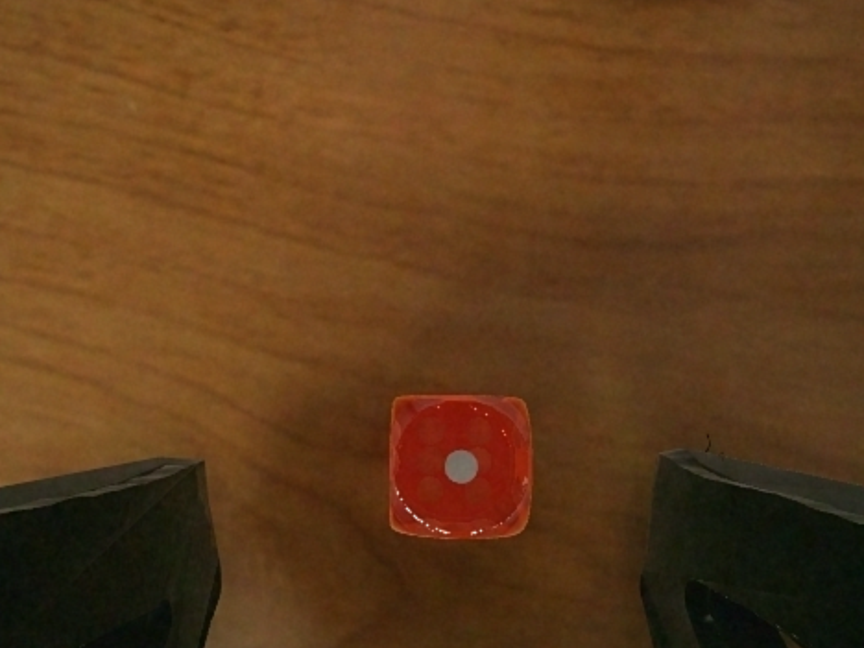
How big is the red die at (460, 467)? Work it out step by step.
Physical size ≈ 1.6 cm
Edge pixels: (460, 395), (460, 538)
Size in the image = 538 − 395 = 143 px
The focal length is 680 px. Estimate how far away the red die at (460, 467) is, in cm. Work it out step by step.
Distance from the camera = focal length × physical size / size in the image = 680 × 1.6 / 143 = 7.6 cm
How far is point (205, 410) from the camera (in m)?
0.091
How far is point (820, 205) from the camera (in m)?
0.093
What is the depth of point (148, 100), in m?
0.094
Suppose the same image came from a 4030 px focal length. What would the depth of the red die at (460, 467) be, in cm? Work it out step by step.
Distance from the camera = focal length × physical size / size in the image = 4030 × 1.6 / 143 = 45.1 cm
